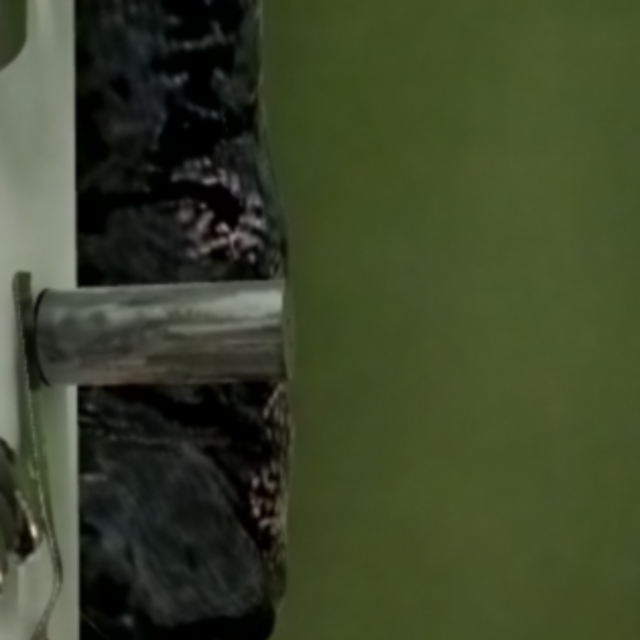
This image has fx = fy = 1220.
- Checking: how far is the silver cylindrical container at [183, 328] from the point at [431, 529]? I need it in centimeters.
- 63.4 centimeters
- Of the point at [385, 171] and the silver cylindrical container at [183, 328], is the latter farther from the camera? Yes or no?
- no
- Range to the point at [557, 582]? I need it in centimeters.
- 96.5 centimeters
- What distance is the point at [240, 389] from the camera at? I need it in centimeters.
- 85.0 centimeters
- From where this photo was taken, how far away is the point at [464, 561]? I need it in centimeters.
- 97.1 centimeters
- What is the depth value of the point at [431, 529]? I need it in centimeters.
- 97.6 centimeters
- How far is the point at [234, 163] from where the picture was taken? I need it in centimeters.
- 87.5 centimeters
